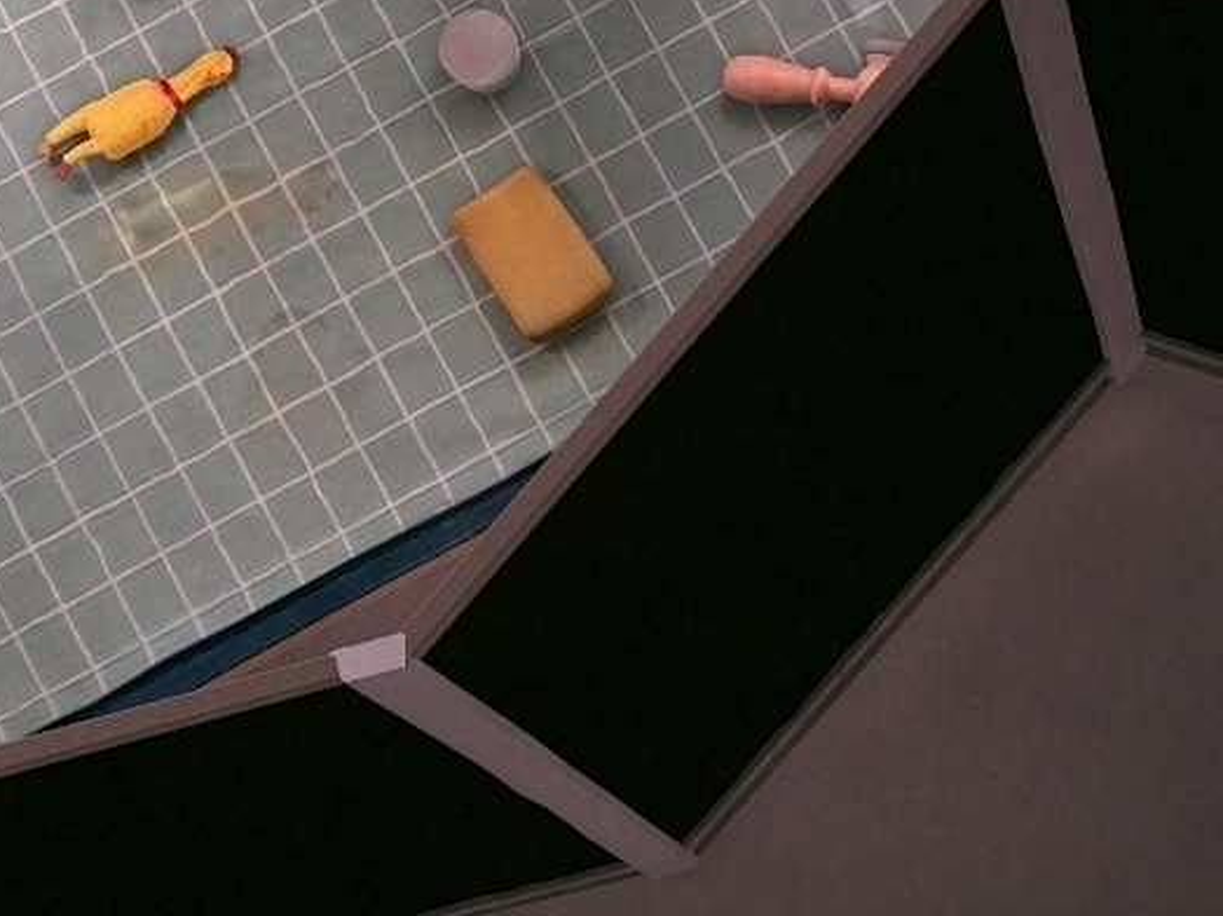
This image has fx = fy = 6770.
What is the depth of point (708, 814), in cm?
515.7
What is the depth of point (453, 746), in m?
4.054
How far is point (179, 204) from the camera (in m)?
4.729
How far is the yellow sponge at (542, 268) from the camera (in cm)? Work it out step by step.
Actual span ~ 10.8 cm
Edge pixels: (490, 190), (577, 320)
Span in the image = sqrt((577 - 490)**2 + (320 - 190)**2) = 156 px
Depth = focal length * actual span / span in the image = 6770 * 10.8 / 156 = 468.7 cm
